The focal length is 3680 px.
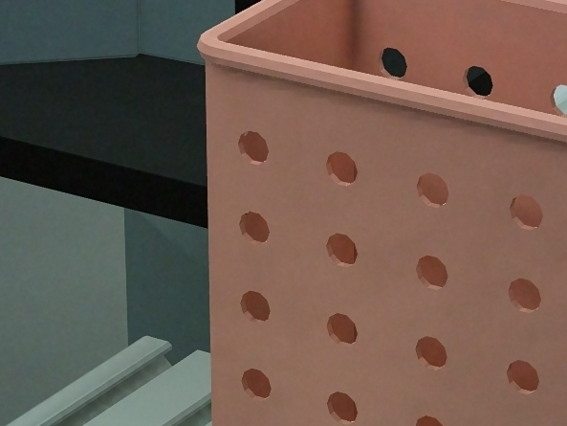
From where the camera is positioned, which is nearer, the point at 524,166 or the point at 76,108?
the point at 524,166

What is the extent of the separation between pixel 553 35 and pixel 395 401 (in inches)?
4.06

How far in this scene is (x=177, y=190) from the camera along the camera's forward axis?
176.4cm

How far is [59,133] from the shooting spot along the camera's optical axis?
181.7cm

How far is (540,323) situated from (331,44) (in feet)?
0.380

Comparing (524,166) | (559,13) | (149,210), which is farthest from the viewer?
(149,210)

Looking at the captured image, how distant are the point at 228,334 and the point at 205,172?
824 mm

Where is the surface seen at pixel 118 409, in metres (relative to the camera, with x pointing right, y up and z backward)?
(-0.048, -0.057, -1.070)

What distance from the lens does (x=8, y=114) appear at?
72.46 inches

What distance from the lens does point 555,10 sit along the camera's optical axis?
941mm

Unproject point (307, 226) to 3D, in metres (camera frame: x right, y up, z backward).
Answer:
(0.006, -0.003, -0.921)

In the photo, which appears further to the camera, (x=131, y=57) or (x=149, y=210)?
(x=131, y=57)

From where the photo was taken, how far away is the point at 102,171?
1786 mm

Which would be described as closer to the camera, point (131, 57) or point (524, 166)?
point (524, 166)

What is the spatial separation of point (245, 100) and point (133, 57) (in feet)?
3.267

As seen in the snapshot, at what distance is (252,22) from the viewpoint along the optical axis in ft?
3.061

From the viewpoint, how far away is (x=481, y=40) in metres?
0.956

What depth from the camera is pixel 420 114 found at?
0.890 meters

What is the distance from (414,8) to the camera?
0.964 meters

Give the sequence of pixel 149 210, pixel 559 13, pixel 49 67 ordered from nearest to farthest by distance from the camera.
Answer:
pixel 559 13 → pixel 149 210 → pixel 49 67

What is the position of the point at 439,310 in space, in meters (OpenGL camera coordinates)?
(0.038, -0.024, -0.908)

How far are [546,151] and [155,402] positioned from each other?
0.766ft

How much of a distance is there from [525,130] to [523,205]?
98 mm
